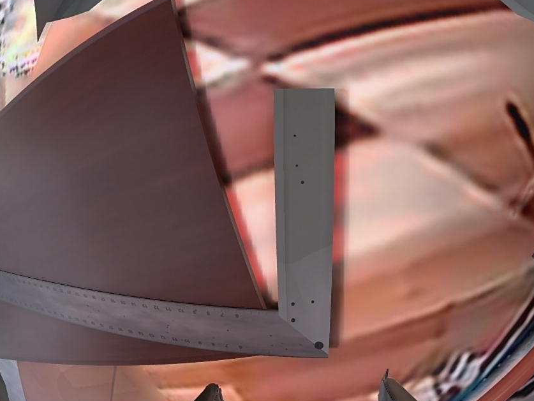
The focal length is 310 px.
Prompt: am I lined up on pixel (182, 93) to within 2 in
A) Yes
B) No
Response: B

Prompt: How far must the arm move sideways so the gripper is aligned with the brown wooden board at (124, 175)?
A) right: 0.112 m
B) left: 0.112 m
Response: B

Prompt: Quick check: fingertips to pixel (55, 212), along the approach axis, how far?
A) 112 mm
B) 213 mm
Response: A

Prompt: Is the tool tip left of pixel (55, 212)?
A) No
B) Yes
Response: A

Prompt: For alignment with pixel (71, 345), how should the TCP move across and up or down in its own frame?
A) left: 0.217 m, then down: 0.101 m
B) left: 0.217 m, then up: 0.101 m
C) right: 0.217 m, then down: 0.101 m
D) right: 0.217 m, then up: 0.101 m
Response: A

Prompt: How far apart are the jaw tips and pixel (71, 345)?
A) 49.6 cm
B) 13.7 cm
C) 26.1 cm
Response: C

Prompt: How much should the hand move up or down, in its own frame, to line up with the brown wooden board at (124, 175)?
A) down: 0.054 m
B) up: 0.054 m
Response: B

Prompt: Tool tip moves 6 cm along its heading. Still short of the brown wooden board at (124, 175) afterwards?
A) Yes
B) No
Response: A

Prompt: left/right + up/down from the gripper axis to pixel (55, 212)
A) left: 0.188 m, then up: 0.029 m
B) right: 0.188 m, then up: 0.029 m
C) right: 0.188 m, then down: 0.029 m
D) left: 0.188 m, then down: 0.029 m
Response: A

